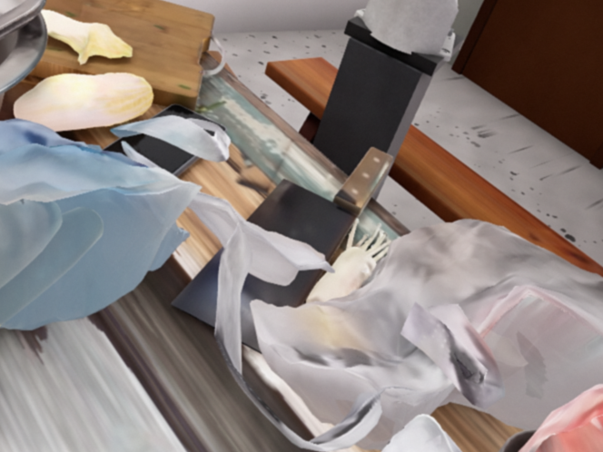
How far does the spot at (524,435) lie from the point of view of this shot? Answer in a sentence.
That's 12.9 in.

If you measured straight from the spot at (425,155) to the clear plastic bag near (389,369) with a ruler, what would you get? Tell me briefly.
Straight line: 40.8 in.

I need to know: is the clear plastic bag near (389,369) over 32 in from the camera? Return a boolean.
False

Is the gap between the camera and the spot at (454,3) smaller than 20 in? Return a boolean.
False

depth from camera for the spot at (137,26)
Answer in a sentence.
It's 28.9 in away.

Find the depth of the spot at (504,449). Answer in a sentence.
It's roughly 12.4 in from the lens.

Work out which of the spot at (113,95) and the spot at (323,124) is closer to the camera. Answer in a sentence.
The nearer one is the spot at (113,95).

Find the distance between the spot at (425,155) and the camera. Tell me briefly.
51.7 in, roughly.

